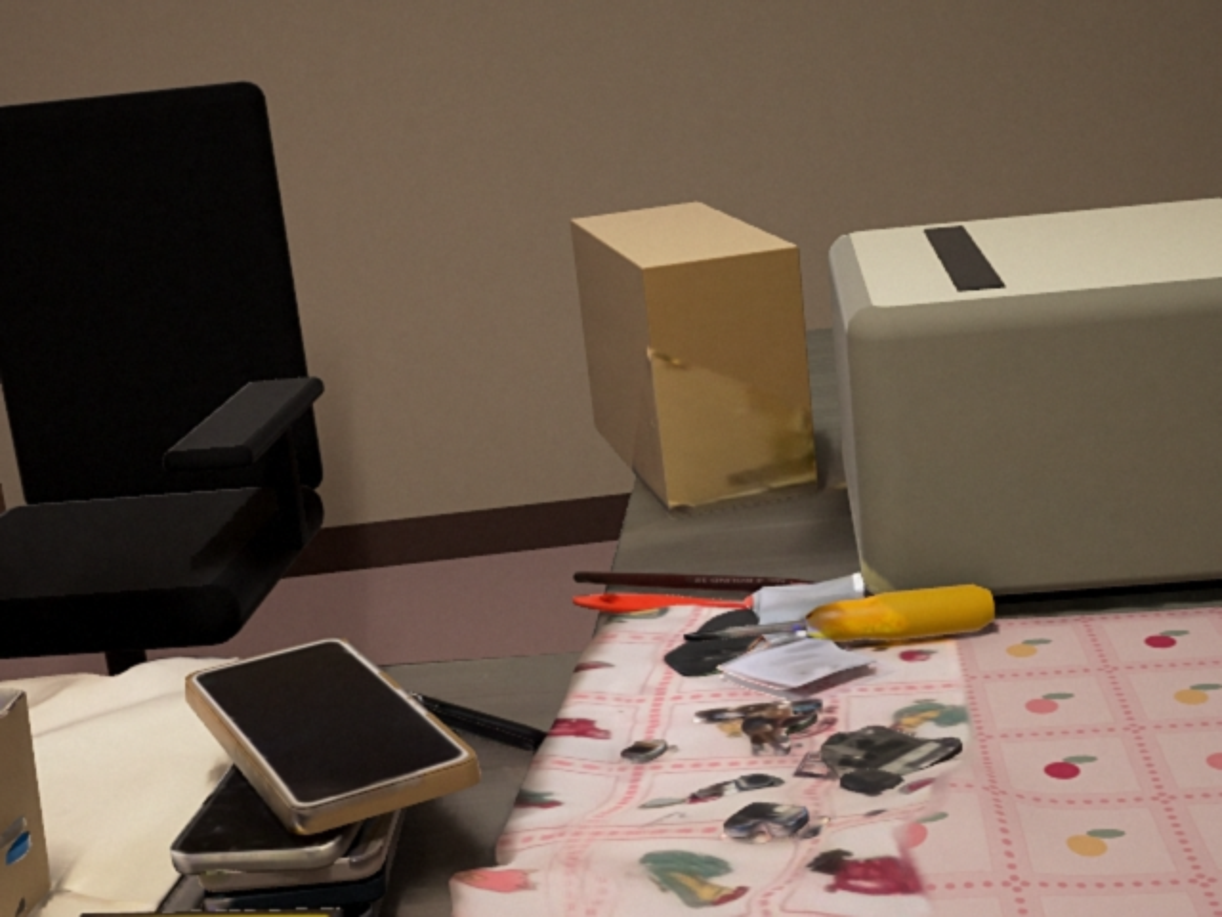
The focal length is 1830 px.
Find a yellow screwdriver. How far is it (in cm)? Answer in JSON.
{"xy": [888, 616], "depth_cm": 93.1}
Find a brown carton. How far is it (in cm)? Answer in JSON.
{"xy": [678, 363], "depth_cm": 116.9}
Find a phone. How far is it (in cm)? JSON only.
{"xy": [367, 751], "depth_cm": 76.2}
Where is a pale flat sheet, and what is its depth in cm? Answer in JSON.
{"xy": [772, 660], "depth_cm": 91.9}
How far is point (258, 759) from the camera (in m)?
0.765
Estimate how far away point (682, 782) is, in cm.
81.2
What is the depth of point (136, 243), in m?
2.367
